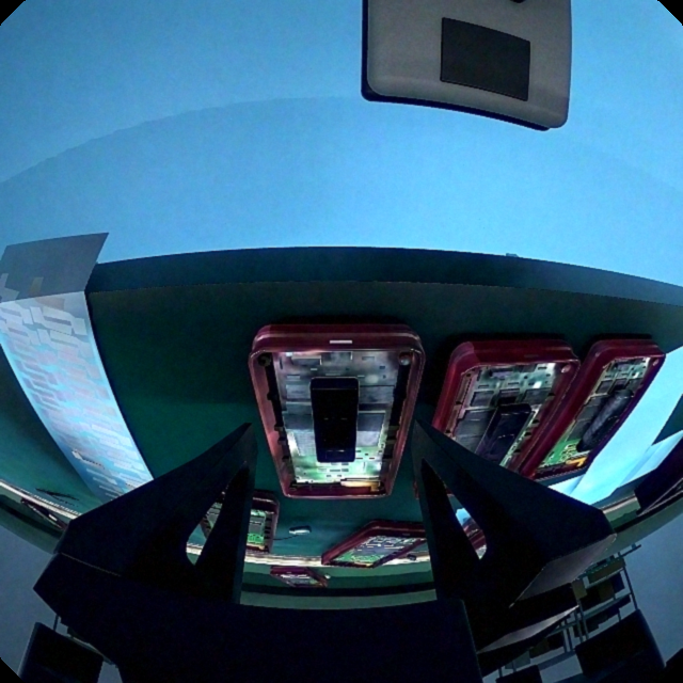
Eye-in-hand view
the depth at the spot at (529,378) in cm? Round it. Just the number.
11
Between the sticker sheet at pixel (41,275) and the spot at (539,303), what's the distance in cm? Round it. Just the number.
21
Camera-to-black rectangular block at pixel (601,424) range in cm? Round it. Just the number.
12
